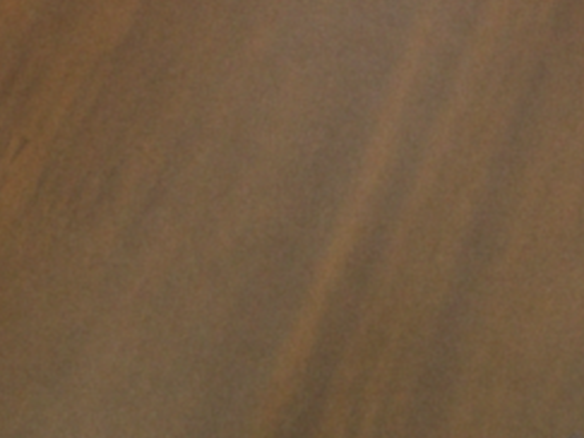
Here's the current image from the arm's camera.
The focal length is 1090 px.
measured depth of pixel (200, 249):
23.0 cm
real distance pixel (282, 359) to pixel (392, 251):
3.3 cm
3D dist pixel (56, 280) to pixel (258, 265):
4.3 cm
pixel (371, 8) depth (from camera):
24.7 cm
